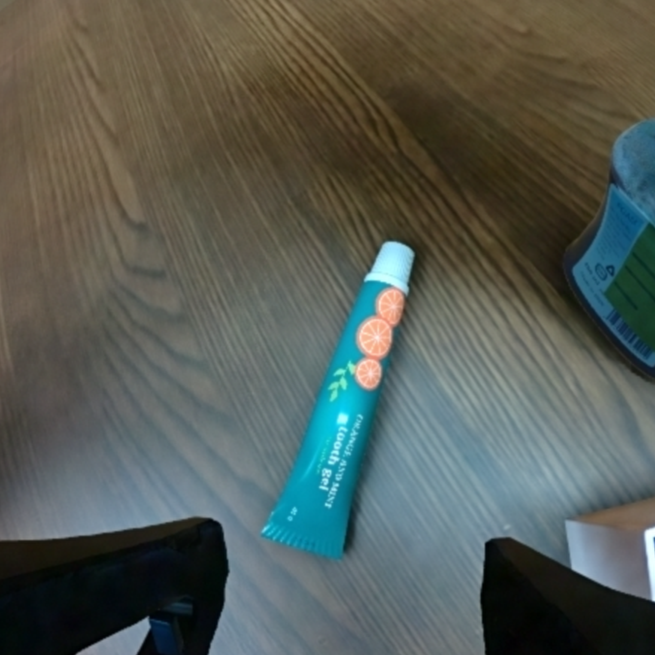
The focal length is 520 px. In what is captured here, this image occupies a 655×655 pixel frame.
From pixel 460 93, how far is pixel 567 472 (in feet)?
0.734

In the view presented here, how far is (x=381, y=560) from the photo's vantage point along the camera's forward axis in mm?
213

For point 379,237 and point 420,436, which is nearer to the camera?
point 420,436

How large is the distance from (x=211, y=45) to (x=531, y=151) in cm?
25.1

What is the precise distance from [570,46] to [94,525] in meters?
0.406

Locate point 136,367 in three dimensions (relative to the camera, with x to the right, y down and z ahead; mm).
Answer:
(-103, 23, 270)

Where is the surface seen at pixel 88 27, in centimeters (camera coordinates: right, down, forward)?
(-24.0, -27.1, 40.6)

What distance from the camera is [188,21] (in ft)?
1.212

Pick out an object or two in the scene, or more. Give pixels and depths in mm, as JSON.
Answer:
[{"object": "soap pump bottle", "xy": [646, 276], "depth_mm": 159}]

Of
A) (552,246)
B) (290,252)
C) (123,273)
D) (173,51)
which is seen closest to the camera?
(552,246)

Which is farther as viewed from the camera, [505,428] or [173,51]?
[173,51]

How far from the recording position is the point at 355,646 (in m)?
0.202

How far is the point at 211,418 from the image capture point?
25.1cm

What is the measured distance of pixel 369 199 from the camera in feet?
0.895

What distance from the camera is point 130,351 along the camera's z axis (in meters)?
0.274

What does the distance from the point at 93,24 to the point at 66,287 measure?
284 millimetres

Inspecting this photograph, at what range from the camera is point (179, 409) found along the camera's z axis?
0.842 feet

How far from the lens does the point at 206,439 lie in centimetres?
24.8
